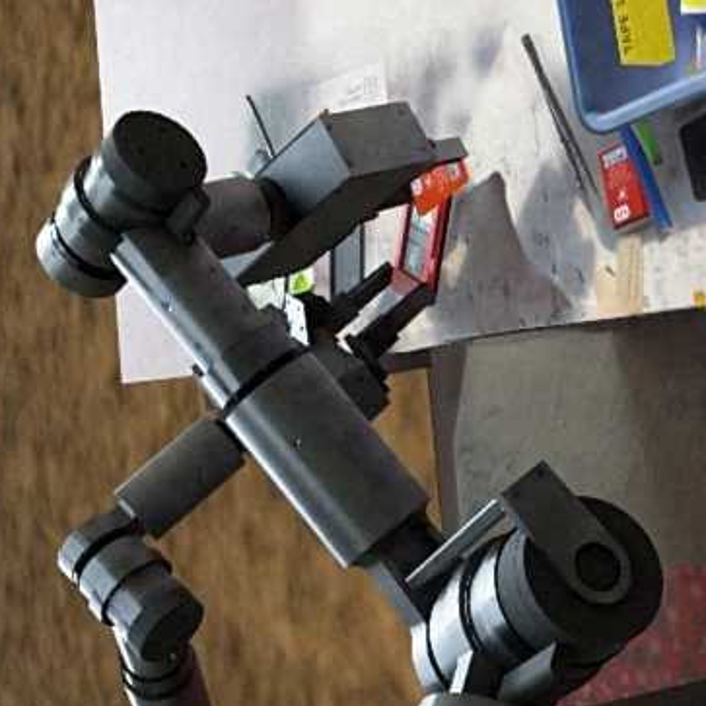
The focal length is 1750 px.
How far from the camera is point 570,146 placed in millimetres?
1175

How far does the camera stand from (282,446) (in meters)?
0.92

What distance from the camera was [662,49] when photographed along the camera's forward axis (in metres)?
1.07

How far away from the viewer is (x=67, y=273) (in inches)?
38.36

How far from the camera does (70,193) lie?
0.95 meters

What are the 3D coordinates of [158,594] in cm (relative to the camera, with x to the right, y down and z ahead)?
(-13.5, 16.8, 122.6)

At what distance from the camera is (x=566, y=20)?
42.34 inches

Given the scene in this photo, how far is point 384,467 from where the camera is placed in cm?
92.0

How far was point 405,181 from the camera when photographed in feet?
3.66

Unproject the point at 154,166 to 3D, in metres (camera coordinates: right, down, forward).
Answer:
(-0.105, -0.099, 0.926)

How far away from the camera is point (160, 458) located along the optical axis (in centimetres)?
128.4

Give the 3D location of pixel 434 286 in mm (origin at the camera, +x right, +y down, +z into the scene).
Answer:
(62, -50, 1328)
